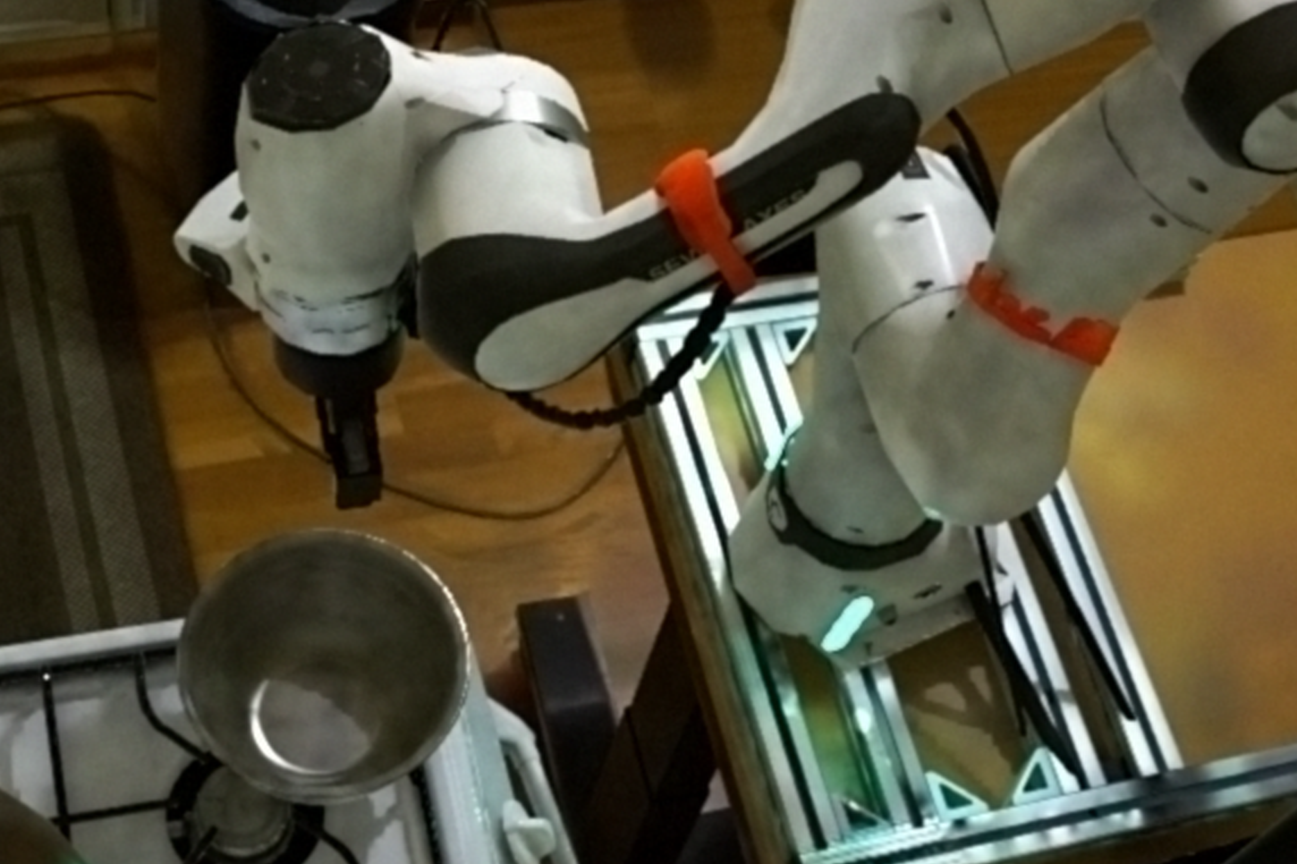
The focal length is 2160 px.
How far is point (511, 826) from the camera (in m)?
1.444
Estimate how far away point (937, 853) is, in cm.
155.1
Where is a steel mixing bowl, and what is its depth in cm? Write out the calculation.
Pixel: (336, 685)
Edges: (223, 764), (423, 563)
Size in the image = sqrt((423 - 223)^2 + (764 - 563)^2) = 284 px
Physical size ≈ 17.7 cm
Distance = focal length * physical size / size in the image = 2160 * 17.7 / 284 = 134.6 cm
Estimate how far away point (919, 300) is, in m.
1.297
